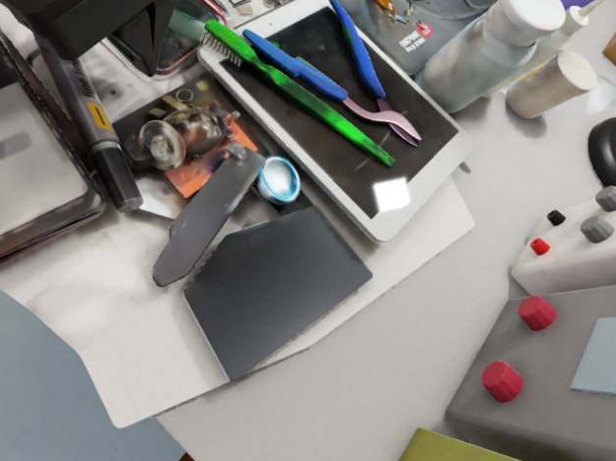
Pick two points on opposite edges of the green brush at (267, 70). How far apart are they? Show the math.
Real size ≈ 15.7 cm
Edges: (204, 28), (381, 147)
Size in pixels = √((381 - 204)² + (147 - 28)²) = 213 px
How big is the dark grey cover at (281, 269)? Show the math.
Real size ≈ 10.9 cm
Edges: (201, 330), (335, 229)
Size in pixels = √((335 - 201)² + (330 - 229)²) = 168 px
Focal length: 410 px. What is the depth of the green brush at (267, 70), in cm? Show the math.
Distance = focal length · real size / size in pixels = 410 · 15.7 / 213 = 30.2 cm
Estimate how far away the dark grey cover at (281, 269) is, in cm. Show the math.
Distance = focal length · real size / size in pixels = 410 · 10.9 / 168 = 26.6 cm
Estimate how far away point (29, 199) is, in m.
0.21
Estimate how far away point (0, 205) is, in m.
0.21
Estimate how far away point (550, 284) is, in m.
0.32
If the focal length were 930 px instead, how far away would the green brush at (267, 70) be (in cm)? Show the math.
Distance = focal length · real size / size in pixels = 930 · 15.7 / 213 = 68.5 cm
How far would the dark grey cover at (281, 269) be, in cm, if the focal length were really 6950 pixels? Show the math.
Distance = focal length · real size / size in pixels = 6950 · 10.9 / 168 = 450.9 cm
